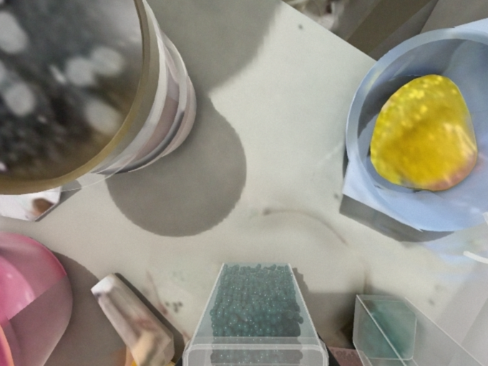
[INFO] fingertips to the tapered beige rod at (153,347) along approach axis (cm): 4
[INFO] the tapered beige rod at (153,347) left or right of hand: left
